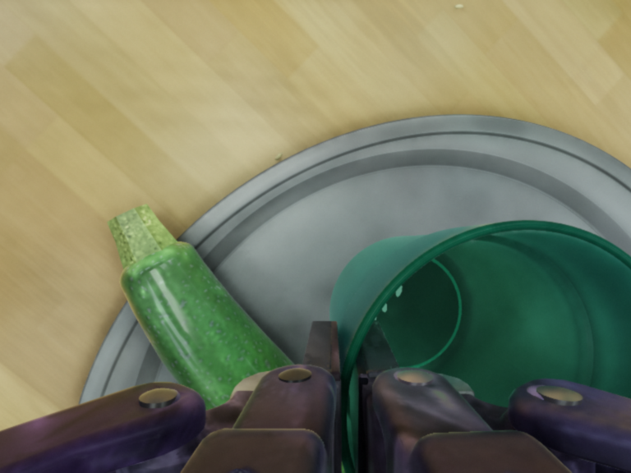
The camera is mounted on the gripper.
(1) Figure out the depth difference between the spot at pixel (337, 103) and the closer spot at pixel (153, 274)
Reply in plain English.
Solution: Compared with the spot at pixel (153, 274), the spot at pixel (337, 103) is farther from the lens by 4.5 cm.
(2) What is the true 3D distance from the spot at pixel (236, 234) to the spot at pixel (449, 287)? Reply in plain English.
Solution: The spot at pixel (449, 287) lies at a distance from the spot at pixel (236, 234) of about 10.0 cm.
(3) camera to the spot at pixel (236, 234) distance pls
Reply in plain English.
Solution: Judging by eye, the spot at pixel (236, 234) is 19.8 cm from the camera.
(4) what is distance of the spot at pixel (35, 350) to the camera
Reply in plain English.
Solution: The spot at pixel (35, 350) lies at roughly 19.9 cm from the camera.
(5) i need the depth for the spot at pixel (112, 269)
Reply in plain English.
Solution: In this image, the depth of the spot at pixel (112, 269) is roughly 20.0 cm.
